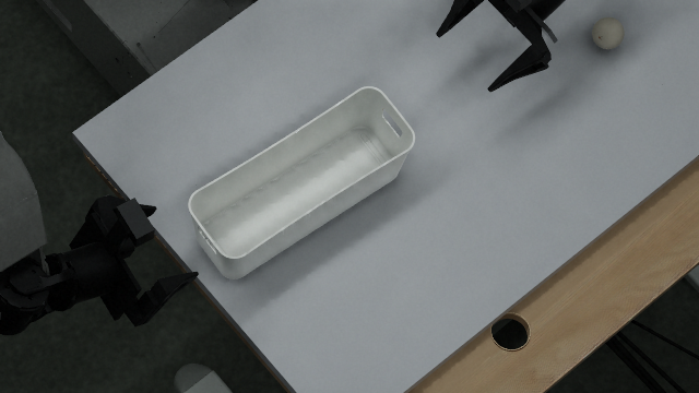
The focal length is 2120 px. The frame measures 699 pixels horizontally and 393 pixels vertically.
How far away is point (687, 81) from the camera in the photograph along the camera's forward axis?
2.635 meters

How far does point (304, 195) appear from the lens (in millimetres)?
2528

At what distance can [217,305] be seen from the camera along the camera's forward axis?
2.481m

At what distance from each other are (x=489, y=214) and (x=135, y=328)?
754mm

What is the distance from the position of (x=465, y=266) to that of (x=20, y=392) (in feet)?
2.736

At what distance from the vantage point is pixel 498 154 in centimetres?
257.4

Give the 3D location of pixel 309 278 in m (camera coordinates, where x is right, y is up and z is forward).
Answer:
(-0.047, -0.097, 2.490)

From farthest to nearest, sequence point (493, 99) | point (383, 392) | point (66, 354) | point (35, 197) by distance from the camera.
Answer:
point (66, 354) > point (493, 99) > point (383, 392) > point (35, 197)

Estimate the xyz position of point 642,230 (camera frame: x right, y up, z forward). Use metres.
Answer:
(0.357, -0.042, 2.572)

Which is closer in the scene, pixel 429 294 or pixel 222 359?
pixel 429 294

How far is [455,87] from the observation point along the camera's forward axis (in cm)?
260.4

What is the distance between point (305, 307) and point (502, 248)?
25.0 centimetres

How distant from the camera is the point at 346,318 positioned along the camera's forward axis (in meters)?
2.474

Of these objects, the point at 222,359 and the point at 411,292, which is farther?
the point at 222,359

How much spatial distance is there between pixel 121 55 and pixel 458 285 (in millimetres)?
763

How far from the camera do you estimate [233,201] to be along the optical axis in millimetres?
2506

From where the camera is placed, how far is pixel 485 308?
2.494 meters
